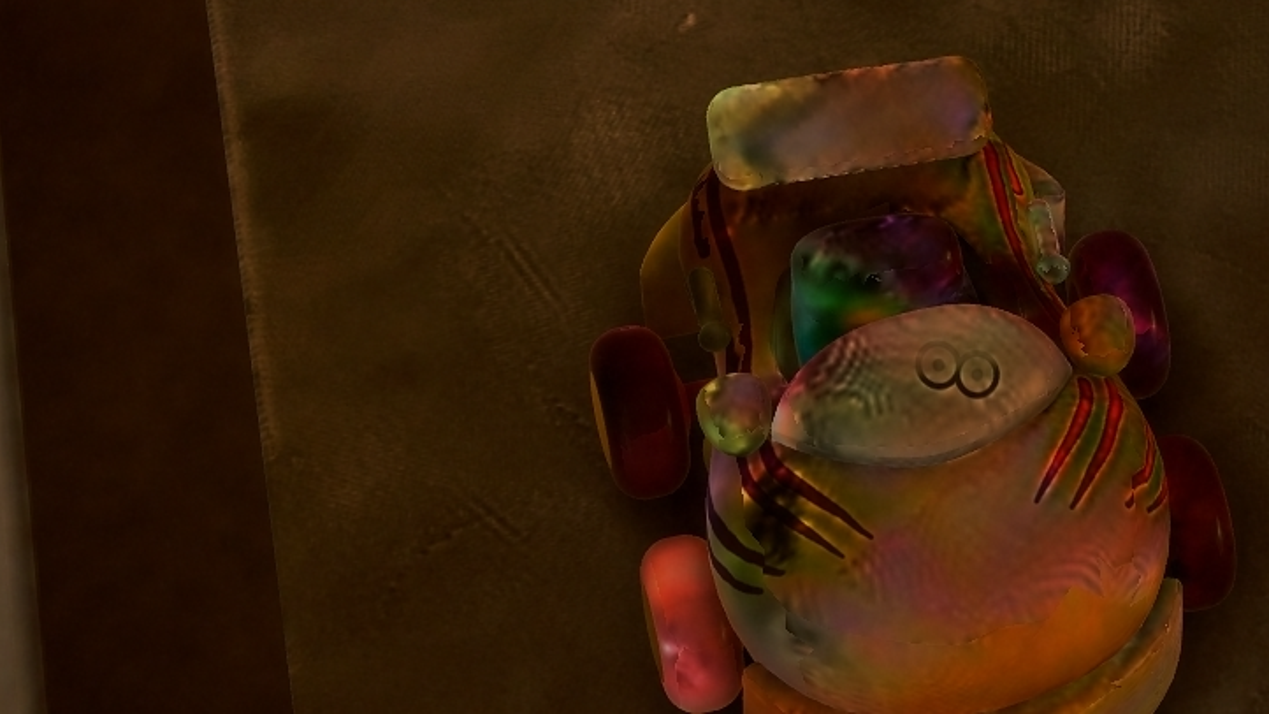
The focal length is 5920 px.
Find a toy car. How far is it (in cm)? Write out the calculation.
Position in the image: (942, 375)
Edges: (602, 450), (1170, 365)
Apparent span = sqrt((1170 - 602)^2 + (450 - 365)^2) = 574 px
Physical span ≈ 10.0 cm
Depth = focal length * physical span / apparent span = 5920 * 10.0 / 574 = 103.1 cm
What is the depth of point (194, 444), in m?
1.724
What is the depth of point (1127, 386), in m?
1.028
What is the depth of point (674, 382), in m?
1.019
